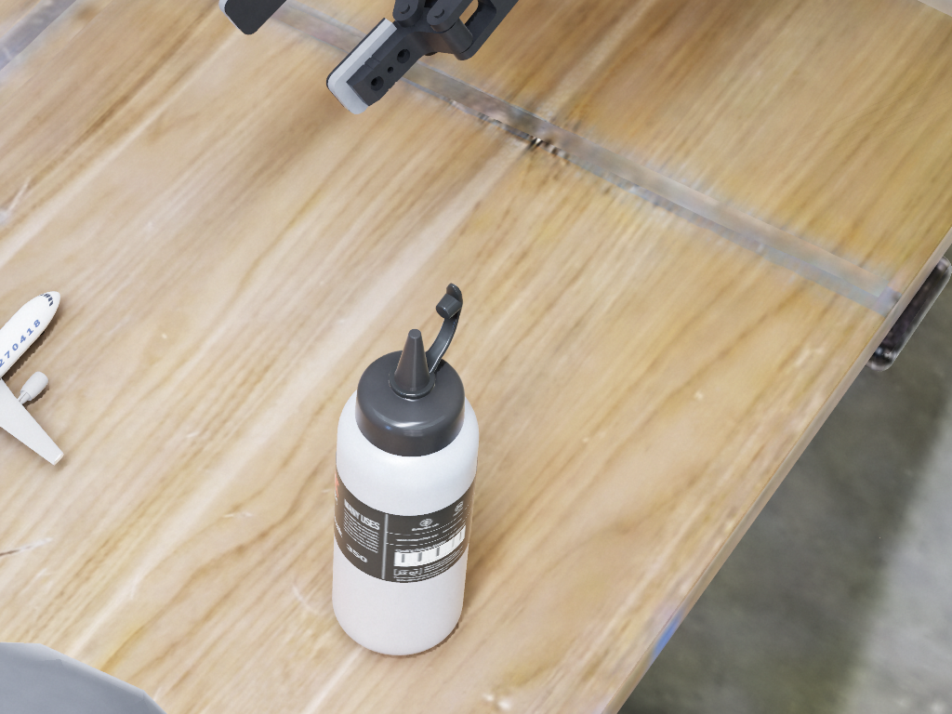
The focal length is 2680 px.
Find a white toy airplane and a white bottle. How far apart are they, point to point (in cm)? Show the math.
White toy airplane: pixel (31, 322), depth ≈ 131.5 cm
White bottle: pixel (419, 529), depth ≈ 115.1 cm
Gap in the image plane ≈ 21.4 cm
Depth gap = 131.5 − 115.1 = 16.4 cm
Distance = √(gap in the image plane² + depth gap²) = √(21.4² + 16.4²) = 27.0 cm
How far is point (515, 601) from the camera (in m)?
1.25
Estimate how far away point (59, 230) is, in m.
1.38
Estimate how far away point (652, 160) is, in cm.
144.1
